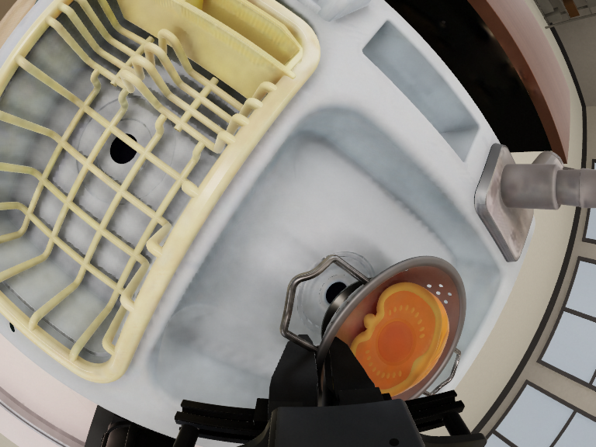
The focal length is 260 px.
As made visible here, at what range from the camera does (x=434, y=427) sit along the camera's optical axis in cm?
6.4

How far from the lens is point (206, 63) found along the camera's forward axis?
107 mm

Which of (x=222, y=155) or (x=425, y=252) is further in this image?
(x=425, y=252)

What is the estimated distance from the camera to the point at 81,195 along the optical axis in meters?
0.116

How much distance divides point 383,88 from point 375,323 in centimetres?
12.0

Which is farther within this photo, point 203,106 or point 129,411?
point 203,106

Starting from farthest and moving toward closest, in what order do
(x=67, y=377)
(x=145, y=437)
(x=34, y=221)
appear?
(x=145, y=437), (x=34, y=221), (x=67, y=377)

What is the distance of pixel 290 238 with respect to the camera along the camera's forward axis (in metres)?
0.168

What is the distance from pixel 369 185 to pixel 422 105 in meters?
0.070

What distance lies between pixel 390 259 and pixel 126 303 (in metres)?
0.179

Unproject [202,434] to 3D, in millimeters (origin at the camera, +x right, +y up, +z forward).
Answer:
(-32, -72, 64)

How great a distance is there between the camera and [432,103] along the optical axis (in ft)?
0.477

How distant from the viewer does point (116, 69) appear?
11.2 cm

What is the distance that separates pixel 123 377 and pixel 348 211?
0.167 meters

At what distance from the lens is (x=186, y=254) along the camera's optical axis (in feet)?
0.299

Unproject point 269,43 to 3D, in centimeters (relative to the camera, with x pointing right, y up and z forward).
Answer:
(-1.2, 7.7, 9.3)

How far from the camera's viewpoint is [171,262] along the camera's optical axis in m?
0.083
